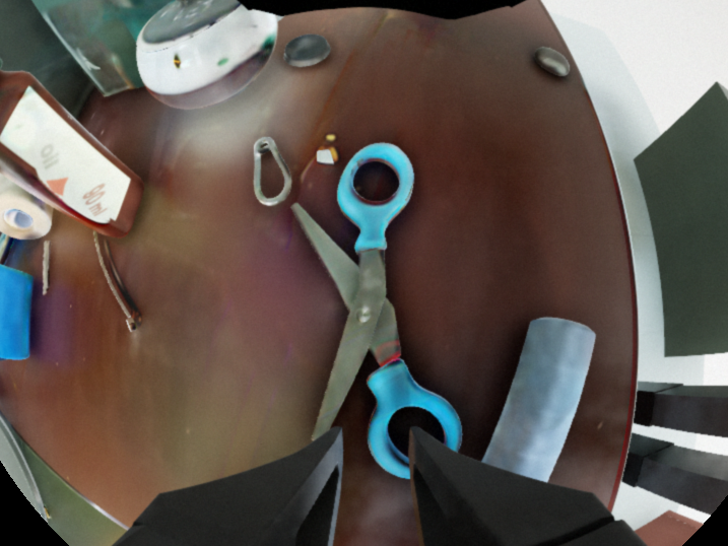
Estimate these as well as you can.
> Does the ray from the fingers go within 30 mm of the blue handled scissors at (361, 303)? Write 1 for yes and 0 for no.
0
> In the wrist cam view, is the dark grey teapot lid at (181, 17) up or down from where the gripper points, and by how much? Give it in mm.
up by 185 mm
> how much the gripper must go left-right, up-down and front-back for touching the silver carabiner at (287, 183)? Give it in mm.
left by 41 mm, then up by 99 mm, then forward by 43 mm
> In the image seen by the wrist camera, must the arm shift upward or downward to aim at the point at (50, 223)?
up
> For alignment with the point at (141, 308), how should the TCP move across and up or down in its own frame? Give it in mm.
left by 119 mm, then up by 37 mm
> how much to move the arm left or right and up or down so it lines up with the point at (189, 317)
Give it in mm.
left by 87 mm, then up by 36 mm
> How far to go forward till I'm level with the blue handled scissors at (361, 303)? Give it in mm.
23 mm
